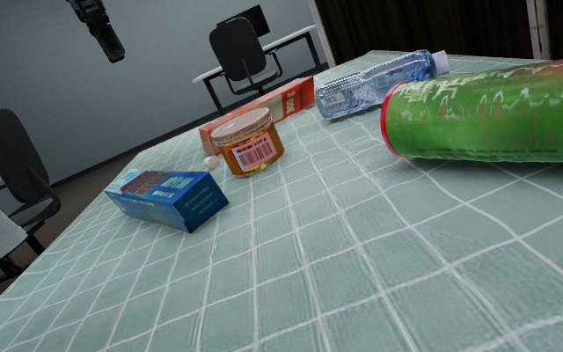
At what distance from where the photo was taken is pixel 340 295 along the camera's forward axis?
0.658 ft

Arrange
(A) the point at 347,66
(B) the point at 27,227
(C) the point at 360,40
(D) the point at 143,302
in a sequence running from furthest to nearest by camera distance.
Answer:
(C) the point at 360,40
(A) the point at 347,66
(B) the point at 27,227
(D) the point at 143,302

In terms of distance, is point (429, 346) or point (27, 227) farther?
point (27, 227)

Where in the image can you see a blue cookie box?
(184, 202)

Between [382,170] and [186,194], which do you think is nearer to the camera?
[382,170]

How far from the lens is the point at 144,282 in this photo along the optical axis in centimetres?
30.4

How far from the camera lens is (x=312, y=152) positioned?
414mm

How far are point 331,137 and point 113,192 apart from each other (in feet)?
0.965

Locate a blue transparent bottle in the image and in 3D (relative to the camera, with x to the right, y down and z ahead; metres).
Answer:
(339, 105), at (0.080, -0.098, 0.476)

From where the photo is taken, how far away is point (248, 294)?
23.5 cm

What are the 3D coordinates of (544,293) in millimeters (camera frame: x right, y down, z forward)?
(118, 53, 154)

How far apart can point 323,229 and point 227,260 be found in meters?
0.083

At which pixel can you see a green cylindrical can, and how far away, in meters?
(409, 121), 0.265 meters

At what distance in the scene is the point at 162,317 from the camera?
0.251 m

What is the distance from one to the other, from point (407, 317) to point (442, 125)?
0.460ft

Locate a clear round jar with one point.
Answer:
[244,163]

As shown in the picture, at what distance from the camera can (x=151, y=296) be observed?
28.1 centimetres

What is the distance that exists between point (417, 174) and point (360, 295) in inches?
5.17

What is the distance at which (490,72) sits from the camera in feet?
0.764

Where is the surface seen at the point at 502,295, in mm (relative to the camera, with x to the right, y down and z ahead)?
(103, 55, 160)

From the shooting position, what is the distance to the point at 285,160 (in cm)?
42.7
